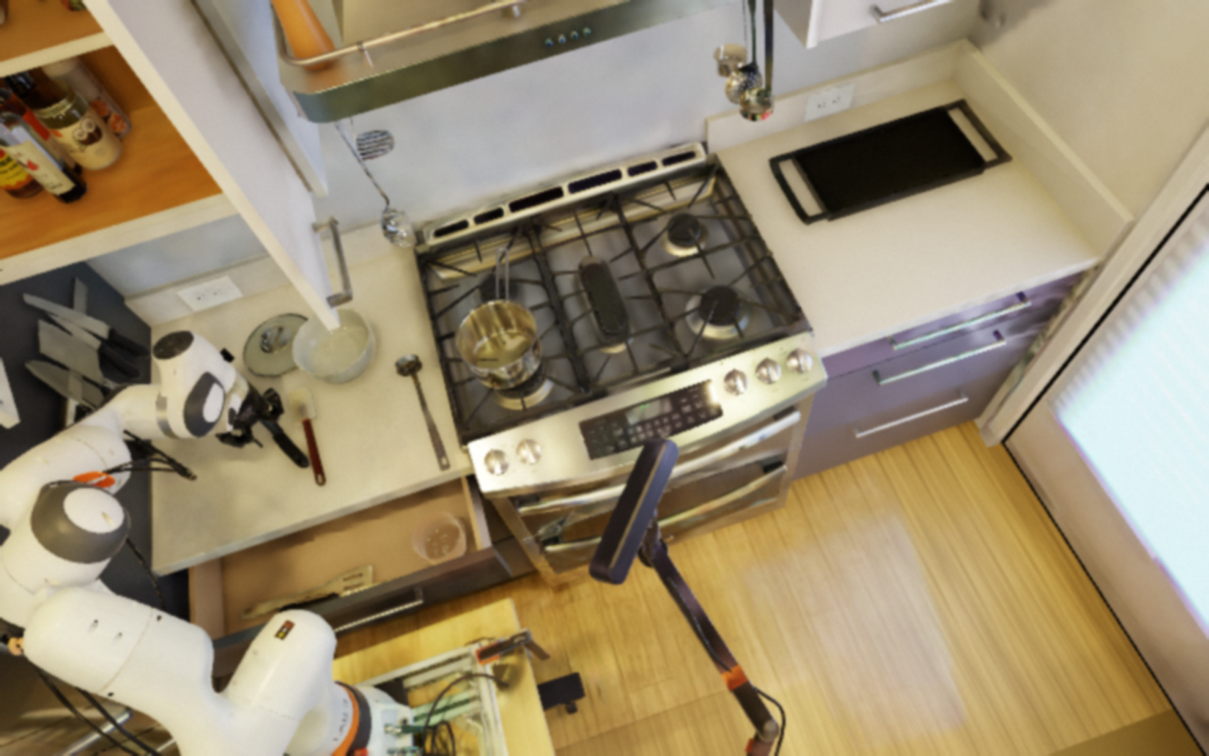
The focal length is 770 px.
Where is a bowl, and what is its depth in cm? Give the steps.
Position in the image: (310, 348)
Opposite edges: (294, 361), (373, 335)
Size in the image = √((373 - 294)² + (361 - 335)²) = 83 px
Actual size ≈ 18.5 cm
Distance = focal length × actual size / size in the image = 770 × 18.5 / 83 = 171.6 cm
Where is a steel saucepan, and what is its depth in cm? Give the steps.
Position in the image: (523, 331)
Opposite edges: (453, 339), (528, 308)
Size in the image = √((528 - 453)² + (339 - 308)²) = 81 px
Actual size ≈ 16.8 cm
Distance = focal length × actual size / size in the image = 770 × 16.8 / 81 = 159.7 cm
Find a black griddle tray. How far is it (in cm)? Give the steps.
Position in the image: (928, 136)
Opposite edges: (784, 194), (990, 131)
Size in the image = √((990 - 784)² + (194 - 131)²) = 215 px
Actual size ≈ 52.7 cm
Distance = focal length × actual size / size in the image = 770 × 52.7 / 215 = 188.7 cm
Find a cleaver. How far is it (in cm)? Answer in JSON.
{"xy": [87, 364], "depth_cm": 154.8}
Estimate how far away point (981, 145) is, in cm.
187.6
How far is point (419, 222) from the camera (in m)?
1.886
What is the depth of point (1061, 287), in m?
1.811
